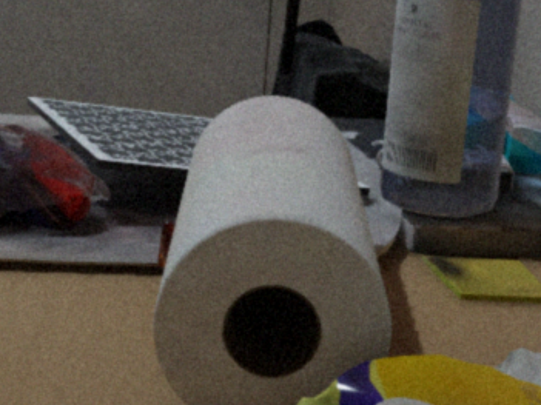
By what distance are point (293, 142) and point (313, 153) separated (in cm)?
1.5

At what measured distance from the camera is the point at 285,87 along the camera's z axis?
6.458 feet

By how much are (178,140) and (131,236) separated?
18.2 centimetres

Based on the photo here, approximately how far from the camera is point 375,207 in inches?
37.38

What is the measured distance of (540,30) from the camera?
126.3cm

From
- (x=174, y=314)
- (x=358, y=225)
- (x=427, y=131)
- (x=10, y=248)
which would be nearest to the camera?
(x=174, y=314)

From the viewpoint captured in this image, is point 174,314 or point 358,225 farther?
point 358,225

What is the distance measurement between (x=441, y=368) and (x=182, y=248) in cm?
12.6

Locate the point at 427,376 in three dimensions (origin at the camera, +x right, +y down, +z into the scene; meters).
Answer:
(0.063, 0.070, 0.535)

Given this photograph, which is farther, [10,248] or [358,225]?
[10,248]

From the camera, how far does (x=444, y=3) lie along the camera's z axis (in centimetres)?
87.0

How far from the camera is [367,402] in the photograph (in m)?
0.529

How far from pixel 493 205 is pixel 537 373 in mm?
294

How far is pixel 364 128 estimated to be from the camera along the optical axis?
1.179 meters

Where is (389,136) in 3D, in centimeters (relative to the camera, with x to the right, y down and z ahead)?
(8.1, -4.5, 91.9)

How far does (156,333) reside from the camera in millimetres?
584

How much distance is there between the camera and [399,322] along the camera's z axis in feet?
2.500
